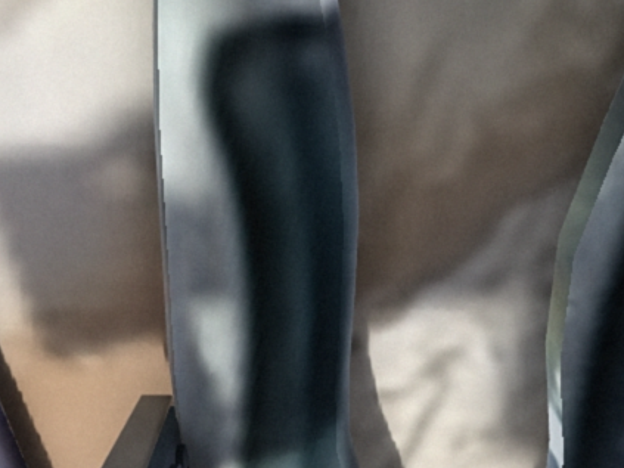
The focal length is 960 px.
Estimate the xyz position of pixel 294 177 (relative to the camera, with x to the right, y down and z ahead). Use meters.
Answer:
(-0.002, -0.006, 0.097)

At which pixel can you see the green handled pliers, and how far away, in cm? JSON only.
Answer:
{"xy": [241, 185], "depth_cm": 9.7}

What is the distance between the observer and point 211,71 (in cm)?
9.0

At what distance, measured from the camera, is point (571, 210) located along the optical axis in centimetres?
10.3

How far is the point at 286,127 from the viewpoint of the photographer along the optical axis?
9.3 cm

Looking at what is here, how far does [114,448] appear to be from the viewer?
0.12 m

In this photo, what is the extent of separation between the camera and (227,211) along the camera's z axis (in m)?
0.10

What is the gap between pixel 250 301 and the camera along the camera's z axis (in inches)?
4.17

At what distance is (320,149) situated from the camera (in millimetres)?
96

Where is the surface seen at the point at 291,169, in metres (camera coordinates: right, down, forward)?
(-0.002, -0.006, 0.096)

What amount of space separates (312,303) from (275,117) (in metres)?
0.02

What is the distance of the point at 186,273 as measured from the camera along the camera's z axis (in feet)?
0.35
